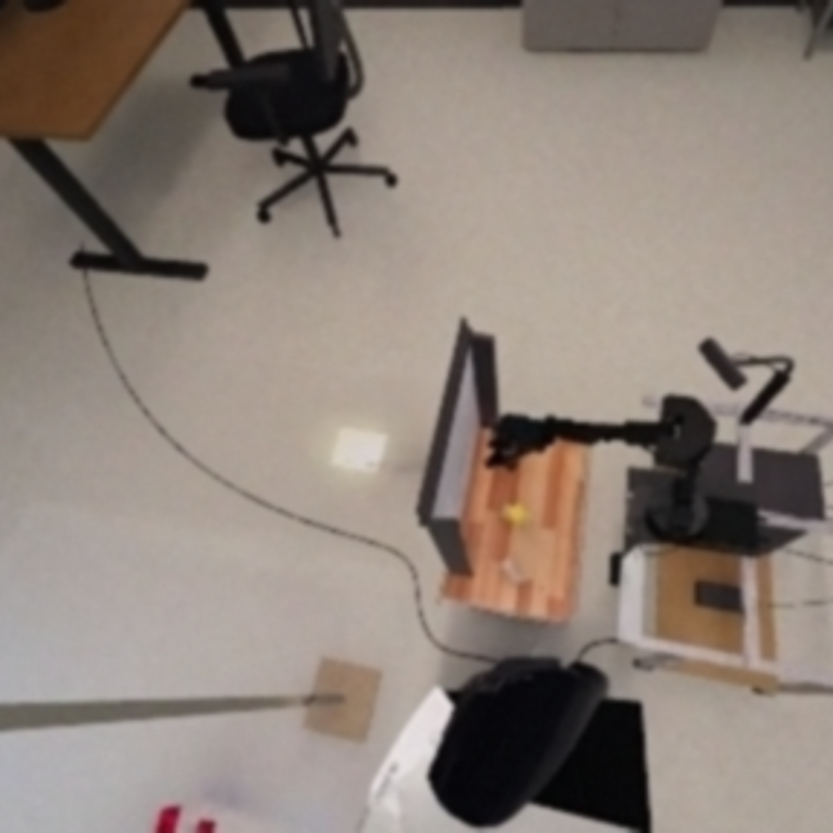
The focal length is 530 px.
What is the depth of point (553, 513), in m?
1.122
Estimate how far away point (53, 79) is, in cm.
174.1
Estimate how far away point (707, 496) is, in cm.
106.7
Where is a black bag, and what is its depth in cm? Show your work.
Location: (510, 712)
Endpoints: (451, 815), (555, 659)
Size in the image = sqrt((555 - 451)**2 + (815 - 659)**2) = 187 px
True size ~ 32.2 cm
Depth = focal length * true size / size in the image = 530 * 32.2 / 187 = 91.3 cm
